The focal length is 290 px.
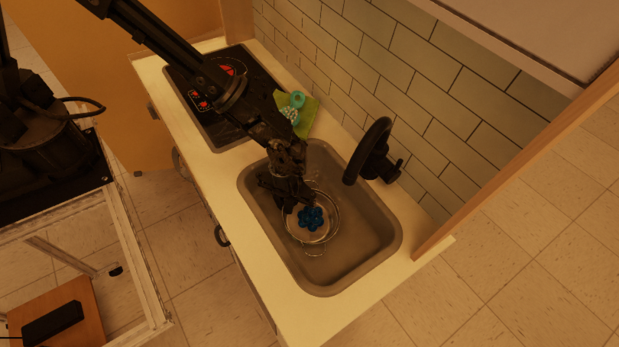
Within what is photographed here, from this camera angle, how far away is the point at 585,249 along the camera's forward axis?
1215mm

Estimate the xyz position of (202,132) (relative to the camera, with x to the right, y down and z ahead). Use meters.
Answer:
(-0.193, -0.073, 0.520)

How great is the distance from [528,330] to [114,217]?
128.1 cm

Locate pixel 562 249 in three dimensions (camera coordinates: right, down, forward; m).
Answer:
(1.009, 0.304, 1.206)

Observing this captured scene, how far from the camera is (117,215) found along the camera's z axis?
440 mm

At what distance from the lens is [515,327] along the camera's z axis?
1019 millimetres

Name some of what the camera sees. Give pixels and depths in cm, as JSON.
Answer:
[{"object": "turquoise brush", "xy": [294, 119], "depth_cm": 52.0}]

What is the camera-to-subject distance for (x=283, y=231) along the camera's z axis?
1.629ft

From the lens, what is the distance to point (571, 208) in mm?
1324

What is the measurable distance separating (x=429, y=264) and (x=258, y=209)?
91.5 centimetres

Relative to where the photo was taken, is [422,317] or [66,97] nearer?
[66,97]

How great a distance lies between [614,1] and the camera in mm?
159

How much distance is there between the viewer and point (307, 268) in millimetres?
463

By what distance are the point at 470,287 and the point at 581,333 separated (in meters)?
0.372

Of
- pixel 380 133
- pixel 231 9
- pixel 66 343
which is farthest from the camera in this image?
pixel 66 343

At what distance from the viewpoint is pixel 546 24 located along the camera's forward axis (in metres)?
0.187

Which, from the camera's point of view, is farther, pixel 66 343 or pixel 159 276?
pixel 159 276

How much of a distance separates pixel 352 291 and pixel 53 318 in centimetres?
93.4
